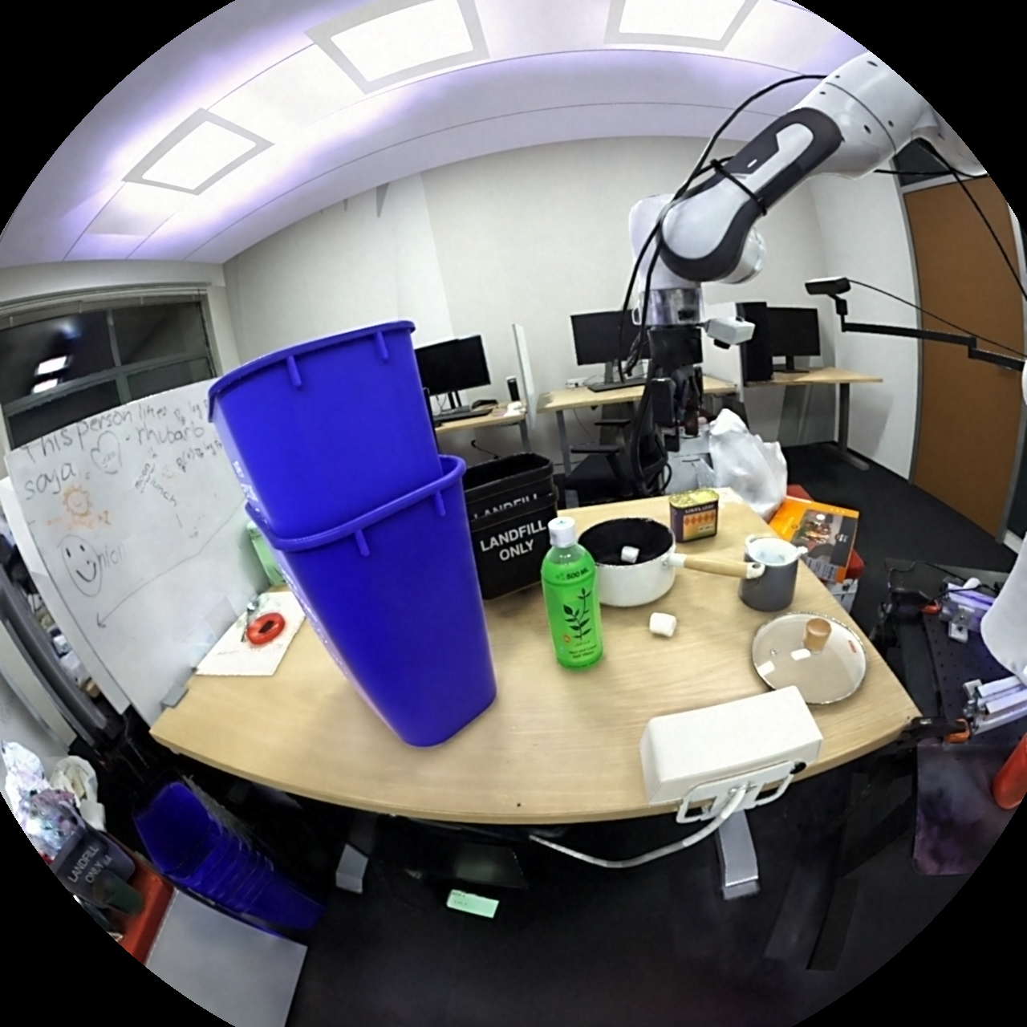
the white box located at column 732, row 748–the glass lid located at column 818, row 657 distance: 196 millimetres
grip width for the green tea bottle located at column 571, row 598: 66 millimetres
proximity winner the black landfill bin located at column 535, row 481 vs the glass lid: The glass lid
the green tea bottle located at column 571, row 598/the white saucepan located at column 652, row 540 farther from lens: The white saucepan
